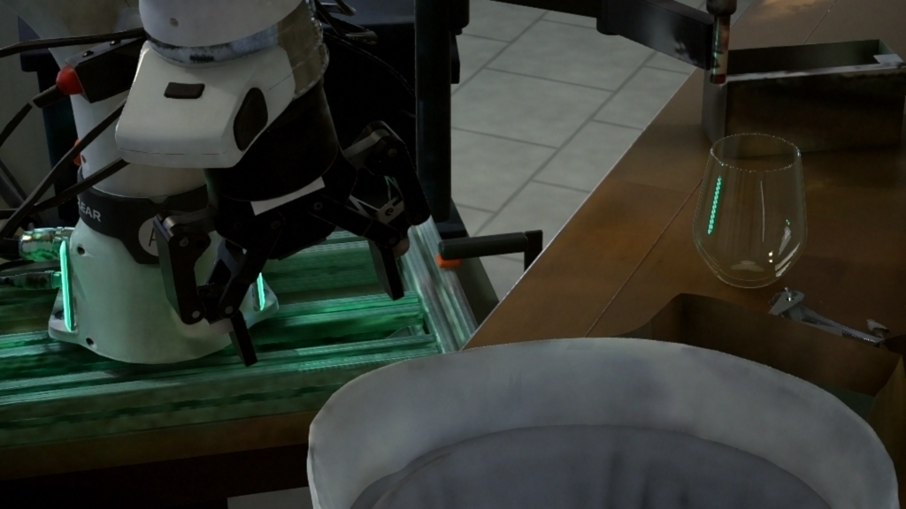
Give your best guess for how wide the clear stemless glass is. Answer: 0.3 ft
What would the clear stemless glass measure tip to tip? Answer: 0.4 ft
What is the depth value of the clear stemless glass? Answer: 5.3 ft
